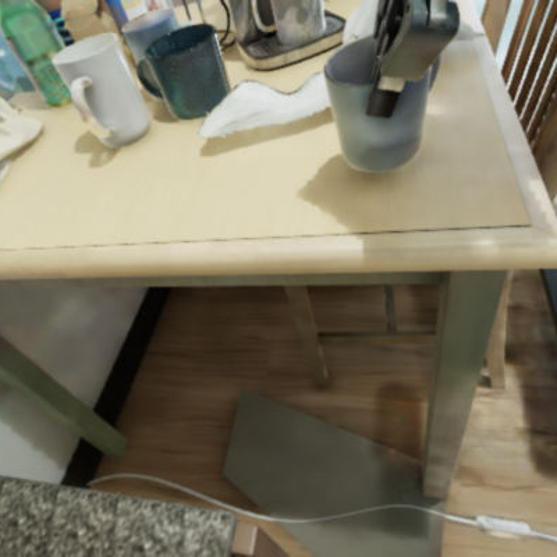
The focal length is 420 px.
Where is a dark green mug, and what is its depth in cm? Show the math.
Location: (195, 85)
Endpoints: (171, 32), (194, 119)
Apparent span = √((194 − 171)² + (119 − 32)²) = 90 px
True span ≈ 13.4 cm
Depth = focal length × true span / apparent span = 420 × 13.4 / 90 = 62.5 cm
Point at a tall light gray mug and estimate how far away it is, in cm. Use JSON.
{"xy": [105, 88], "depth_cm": 54.8}
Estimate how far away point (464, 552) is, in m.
0.830
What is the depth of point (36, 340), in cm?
96.2
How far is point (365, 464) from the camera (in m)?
0.972
